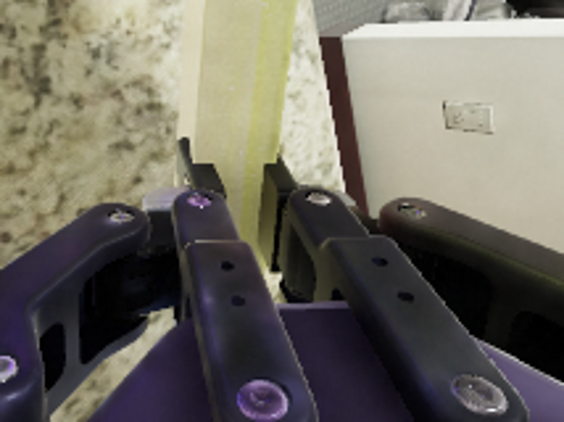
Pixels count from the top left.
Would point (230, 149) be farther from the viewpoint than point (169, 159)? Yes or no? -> no
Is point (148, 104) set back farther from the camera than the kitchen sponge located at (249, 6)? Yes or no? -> yes
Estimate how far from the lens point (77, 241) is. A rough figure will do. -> Point (77, 241) is at a depth of 11 centimeters.
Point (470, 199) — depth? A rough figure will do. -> Point (470, 199) has a depth from the camera of 179 centimeters.
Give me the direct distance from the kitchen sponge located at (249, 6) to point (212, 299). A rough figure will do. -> Taking depth into account, the kitchen sponge located at (249, 6) and point (212, 299) are 7 centimeters apart.
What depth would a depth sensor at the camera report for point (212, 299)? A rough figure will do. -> Point (212, 299) appears at a camera distance of 9 centimeters.
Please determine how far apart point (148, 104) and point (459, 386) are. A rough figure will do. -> The direct distance between point (148, 104) and point (459, 386) works out to 20 centimeters.
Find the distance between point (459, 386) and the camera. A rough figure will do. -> As far as I can tell, point (459, 386) is 8 centimeters from the camera.
